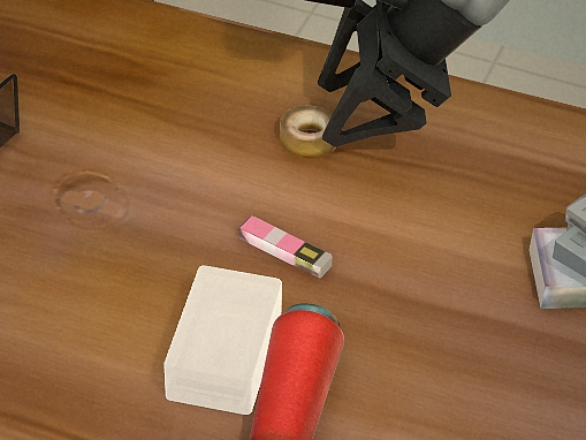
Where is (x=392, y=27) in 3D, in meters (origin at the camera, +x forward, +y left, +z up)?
(1.299, -0.074, 0.144)

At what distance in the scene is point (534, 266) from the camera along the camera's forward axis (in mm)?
1288

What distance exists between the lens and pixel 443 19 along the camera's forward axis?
127.7 centimetres

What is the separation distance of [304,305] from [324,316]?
18 mm

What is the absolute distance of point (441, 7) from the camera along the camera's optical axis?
127.4cm

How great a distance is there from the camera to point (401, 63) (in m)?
1.276

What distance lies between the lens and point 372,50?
1.297m

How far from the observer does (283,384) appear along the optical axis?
3.800ft

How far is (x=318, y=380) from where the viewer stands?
1168 millimetres

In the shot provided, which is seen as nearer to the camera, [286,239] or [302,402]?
[302,402]

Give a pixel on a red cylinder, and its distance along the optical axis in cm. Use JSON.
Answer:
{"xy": [296, 361], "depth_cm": 116.9}

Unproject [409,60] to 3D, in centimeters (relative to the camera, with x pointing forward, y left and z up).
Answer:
(128.9, -8.6, 11.8)

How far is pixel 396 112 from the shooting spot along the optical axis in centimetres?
131.1

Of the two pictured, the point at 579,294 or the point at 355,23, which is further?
the point at 355,23

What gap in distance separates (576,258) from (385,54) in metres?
0.203

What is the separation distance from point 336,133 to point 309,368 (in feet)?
0.779

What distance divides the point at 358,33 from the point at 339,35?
44 millimetres

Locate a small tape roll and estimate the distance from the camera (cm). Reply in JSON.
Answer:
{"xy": [305, 141], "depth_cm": 136.6}

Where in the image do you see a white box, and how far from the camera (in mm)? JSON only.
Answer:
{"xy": [207, 377], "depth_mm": 1173}
